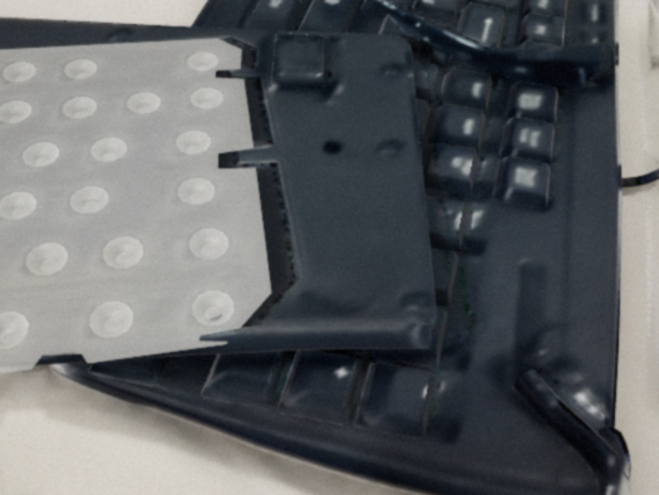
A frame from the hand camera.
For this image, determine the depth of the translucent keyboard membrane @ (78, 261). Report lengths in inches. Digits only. 7.0
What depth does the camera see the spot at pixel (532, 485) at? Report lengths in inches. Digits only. 6.5
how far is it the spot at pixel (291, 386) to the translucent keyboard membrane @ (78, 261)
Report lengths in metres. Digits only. 0.062
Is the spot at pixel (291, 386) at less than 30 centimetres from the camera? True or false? True.
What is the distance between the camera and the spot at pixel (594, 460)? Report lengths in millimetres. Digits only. 168
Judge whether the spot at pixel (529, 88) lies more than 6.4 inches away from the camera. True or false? True.
